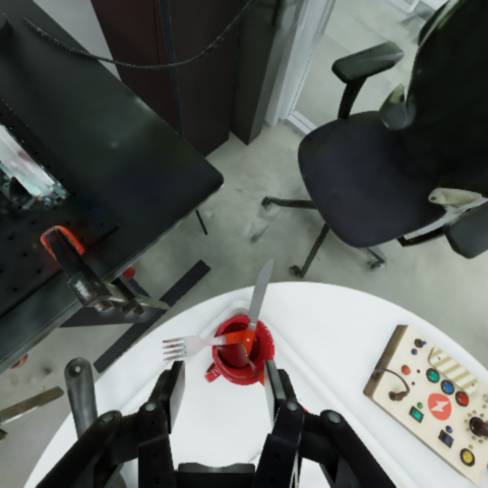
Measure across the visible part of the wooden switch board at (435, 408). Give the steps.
Physical size: about 14.9 cm
Edges: (414, 437), (466, 369)
Size in pixels = sqrt((466 - 414)^2 + (437 - 369)^2) = 86 px
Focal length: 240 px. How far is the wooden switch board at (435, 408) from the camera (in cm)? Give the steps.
Distance = focal length * physical size / size in pixels = 240 * 14.9 / 86 = 41.6 cm
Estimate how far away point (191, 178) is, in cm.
31.0
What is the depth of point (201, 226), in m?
1.204
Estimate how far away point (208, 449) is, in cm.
36.4
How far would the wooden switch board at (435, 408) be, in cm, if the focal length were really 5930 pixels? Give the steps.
Distance = focal length * physical size / size in pixels = 5930 * 14.9 / 86 = 1027.4 cm
